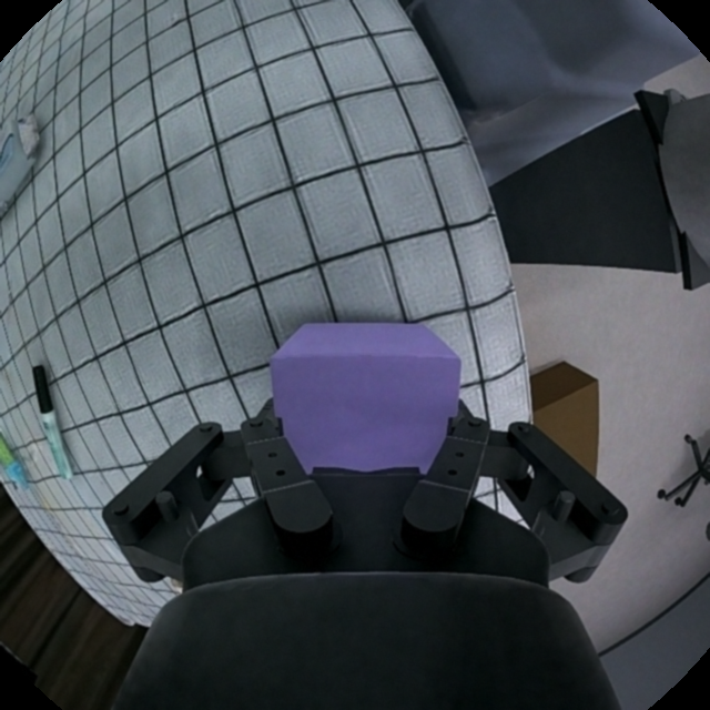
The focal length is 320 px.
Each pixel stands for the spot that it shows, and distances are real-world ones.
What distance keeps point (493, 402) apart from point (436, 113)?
180mm

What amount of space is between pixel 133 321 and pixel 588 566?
259 millimetres

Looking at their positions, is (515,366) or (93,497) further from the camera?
(93,497)

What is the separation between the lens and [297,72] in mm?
135

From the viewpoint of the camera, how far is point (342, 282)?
170 millimetres

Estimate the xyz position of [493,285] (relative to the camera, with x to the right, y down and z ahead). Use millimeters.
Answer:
(80, -40, 168)

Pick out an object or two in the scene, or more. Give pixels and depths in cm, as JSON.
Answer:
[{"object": "pen", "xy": [52, 432], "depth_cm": 19.3}]

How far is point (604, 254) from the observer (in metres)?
0.25

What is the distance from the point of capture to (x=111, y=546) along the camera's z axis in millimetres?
252

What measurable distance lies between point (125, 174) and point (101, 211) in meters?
0.03

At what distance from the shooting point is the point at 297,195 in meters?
0.16

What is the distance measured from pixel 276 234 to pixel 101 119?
0.19 meters

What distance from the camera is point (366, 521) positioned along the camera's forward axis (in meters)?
0.07

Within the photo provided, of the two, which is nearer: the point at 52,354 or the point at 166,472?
the point at 166,472

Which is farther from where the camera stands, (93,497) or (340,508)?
(93,497)

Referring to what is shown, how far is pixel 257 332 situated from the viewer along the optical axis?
179mm

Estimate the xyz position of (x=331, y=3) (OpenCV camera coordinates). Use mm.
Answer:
(-16, -235, 117)

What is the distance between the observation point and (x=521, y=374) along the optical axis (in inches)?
7.18
